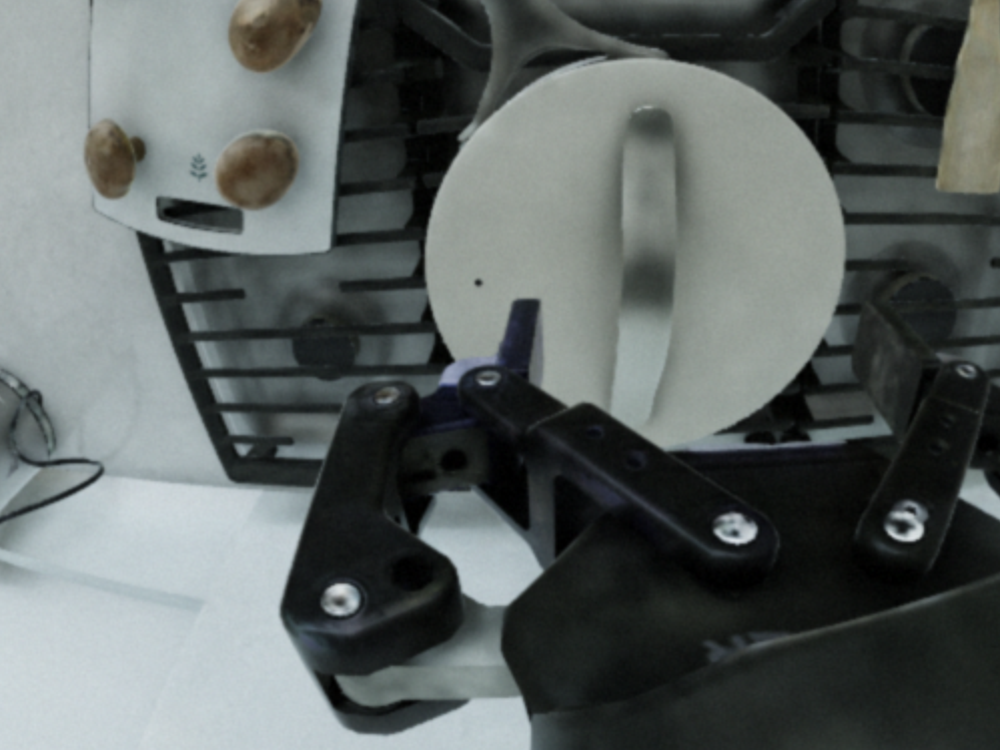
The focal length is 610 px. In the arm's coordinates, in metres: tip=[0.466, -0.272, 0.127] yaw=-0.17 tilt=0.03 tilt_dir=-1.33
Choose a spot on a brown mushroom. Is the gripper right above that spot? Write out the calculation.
Brown mushroom: at (271, 169)
Spot straight below the gripper: (662, 214)
Gap right in the image ≈ -0.213 m
Gap up in the image ≈ 0.007 m
Image right, in the arm's axes = (cos(yaw), sin(yaw)) = (cos(-0.17), sin(-0.17)) = (0.986, -0.169)
Image up, in the arm's axes = (-sin(yaw), cos(yaw)) = (0.169, 0.986)
Move = gap right × image right + gap up × image up = -0.213 × (0.986, -0.169) + 0.007 × (0.169, 0.986) = (-0.209, 0.043) m
New position = tip + move = (0.466, -0.272) + (-0.209, 0.043) = (0.257, -0.229) m
Distance to move = √((-0.209)² + 0.043²) = 0.213 m
Lined up (within 0.02 m)? 0.213 ≥ 0.02, so no
